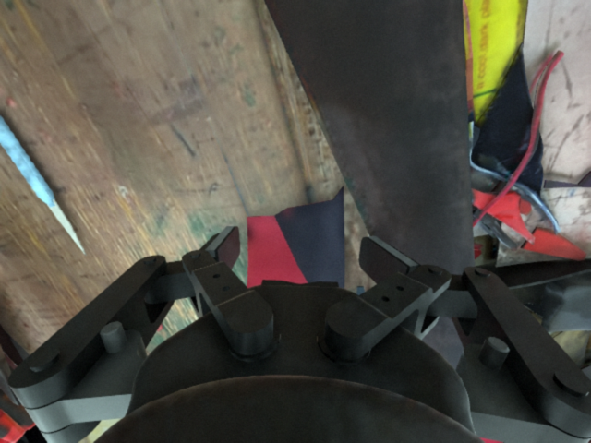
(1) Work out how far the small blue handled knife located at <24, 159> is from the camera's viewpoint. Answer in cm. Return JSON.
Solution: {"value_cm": 13.9}
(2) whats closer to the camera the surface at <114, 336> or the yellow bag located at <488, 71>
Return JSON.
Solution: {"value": "surface at <114, 336>"}
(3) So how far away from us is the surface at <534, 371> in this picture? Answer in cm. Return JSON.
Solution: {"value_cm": 5.2}
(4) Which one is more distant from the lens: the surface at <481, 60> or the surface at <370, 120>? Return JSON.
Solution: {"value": "surface at <481, 60>"}
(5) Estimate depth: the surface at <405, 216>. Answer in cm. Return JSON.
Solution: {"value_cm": 13.1}
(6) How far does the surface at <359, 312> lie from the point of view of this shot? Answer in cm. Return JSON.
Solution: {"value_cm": 6.0}
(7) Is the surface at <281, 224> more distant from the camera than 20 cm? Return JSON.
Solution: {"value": false}
